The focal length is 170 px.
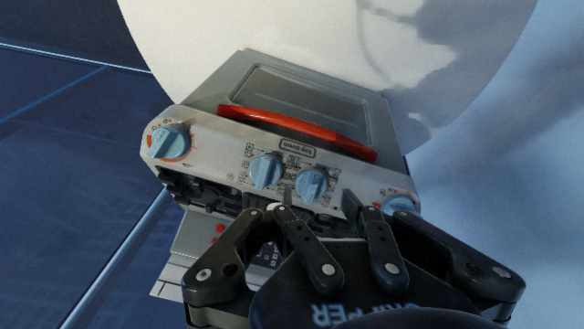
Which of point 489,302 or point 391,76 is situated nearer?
point 489,302

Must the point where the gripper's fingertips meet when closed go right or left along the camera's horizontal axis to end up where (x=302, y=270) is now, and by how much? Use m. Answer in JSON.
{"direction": "left", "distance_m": 0.018}

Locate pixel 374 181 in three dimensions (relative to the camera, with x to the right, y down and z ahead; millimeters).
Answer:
(106, 22, 222)

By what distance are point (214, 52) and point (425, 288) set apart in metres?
0.581

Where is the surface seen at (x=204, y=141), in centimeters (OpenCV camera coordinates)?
(-10.7, -2.9, 21.2)

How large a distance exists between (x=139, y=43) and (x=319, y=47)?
50.0cm

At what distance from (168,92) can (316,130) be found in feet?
2.001

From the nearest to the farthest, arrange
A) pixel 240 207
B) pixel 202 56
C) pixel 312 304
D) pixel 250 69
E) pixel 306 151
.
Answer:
pixel 312 304, pixel 306 151, pixel 240 207, pixel 250 69, pixel 202 56

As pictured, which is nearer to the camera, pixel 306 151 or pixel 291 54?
pixel 306 151

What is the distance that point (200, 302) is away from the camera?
6.3 cm

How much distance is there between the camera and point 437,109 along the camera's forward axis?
1.504 feet

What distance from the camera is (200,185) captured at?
23.2 centimetres

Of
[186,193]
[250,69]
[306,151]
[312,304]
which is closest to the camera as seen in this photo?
[312,304]

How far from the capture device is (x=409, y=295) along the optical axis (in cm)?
6.4

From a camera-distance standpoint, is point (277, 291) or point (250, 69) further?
point (250, 69)

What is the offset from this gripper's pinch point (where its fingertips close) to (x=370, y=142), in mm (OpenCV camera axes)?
(120, -71, 143)

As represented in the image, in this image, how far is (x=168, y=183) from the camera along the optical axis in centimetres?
23.9

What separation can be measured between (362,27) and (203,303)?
1.580ft

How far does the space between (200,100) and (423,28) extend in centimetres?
44.4

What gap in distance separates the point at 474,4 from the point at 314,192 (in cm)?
44.4

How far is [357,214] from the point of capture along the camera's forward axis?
13.0cm

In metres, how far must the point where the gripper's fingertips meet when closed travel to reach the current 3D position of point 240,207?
0.150

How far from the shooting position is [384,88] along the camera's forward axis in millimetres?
443

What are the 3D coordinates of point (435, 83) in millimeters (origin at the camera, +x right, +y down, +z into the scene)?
(344, -193, 412)

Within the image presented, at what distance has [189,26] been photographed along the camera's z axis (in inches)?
16.61

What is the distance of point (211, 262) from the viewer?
2.83 inches

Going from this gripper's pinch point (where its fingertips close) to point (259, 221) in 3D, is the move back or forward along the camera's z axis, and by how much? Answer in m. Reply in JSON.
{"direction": "back", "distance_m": 0.062}
